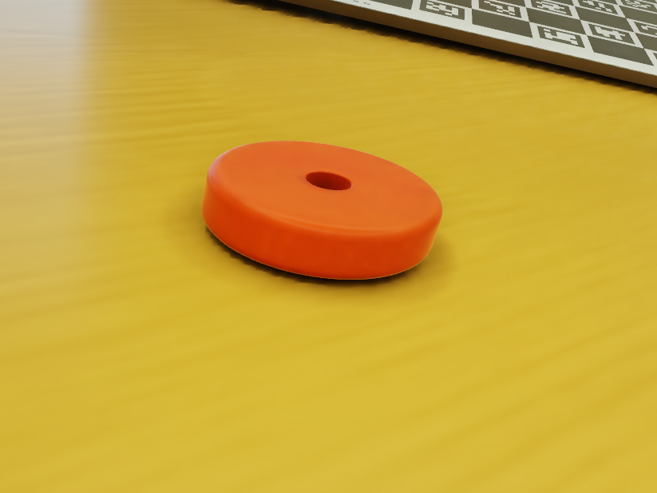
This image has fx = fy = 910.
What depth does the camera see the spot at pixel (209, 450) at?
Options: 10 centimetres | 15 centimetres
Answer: 10 centimetres
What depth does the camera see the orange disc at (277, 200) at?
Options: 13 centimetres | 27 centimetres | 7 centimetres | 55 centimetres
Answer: 13 centimetres
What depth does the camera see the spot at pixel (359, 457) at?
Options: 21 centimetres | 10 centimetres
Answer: 10 centimetres
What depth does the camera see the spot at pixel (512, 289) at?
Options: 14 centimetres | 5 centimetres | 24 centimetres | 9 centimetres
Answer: 14 centimetres
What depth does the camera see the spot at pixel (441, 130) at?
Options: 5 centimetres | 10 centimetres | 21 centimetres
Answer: 21 centimetres
